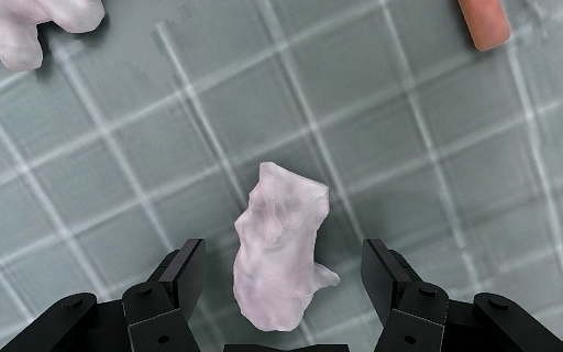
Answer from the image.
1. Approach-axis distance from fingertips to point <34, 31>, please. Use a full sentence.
Projected onto the approach axis, the distance from the fingertips to point <34, 31> comes to 1.2 cm.
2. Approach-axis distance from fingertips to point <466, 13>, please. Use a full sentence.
Projected onto the approach axis, the distance from the fingertips to point <466, 13> comes to 1.0 cm.
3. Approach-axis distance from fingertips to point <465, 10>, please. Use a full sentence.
Projected onto the approach axis, the distance from the fingertips to point <465, 10> comes to 1.0 cm.
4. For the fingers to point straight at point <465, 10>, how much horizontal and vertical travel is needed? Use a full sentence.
The sideways and vertical offset from the gripper's axis to point <465, 10> is 7.7 cm to the right and 10.8 cm up.
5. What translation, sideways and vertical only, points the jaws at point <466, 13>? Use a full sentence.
The sideways and vertical offset from the gripper's axis to point <466, 13> is 7.7 cm to the right and 10.7 cm up.
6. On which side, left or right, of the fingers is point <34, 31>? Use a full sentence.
Horizontally, point <34, 31> is offset from the gripper to the left.
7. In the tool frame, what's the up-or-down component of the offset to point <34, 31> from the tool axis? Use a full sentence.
Relative to where the jaws point in the wrist view, point <34, 31> is 10.0 cm up.
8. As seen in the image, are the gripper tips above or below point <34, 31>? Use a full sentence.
The gripper tips appear below point <34, 31> in the image.
